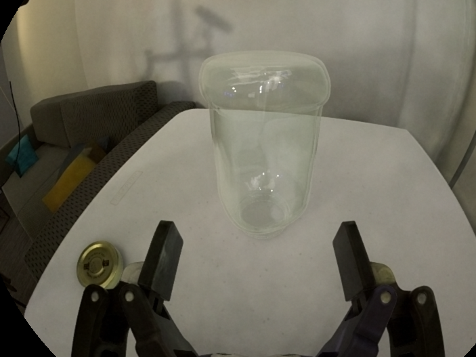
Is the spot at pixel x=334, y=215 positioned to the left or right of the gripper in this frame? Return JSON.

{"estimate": "right"}

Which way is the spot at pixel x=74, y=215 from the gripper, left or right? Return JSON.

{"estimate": "left"}

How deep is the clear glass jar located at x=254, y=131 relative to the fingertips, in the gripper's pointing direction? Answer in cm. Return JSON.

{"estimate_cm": 2.5}

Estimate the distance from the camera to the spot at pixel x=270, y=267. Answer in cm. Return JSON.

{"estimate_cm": 16.9}

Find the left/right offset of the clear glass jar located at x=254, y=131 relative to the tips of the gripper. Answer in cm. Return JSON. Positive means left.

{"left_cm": 0.2}

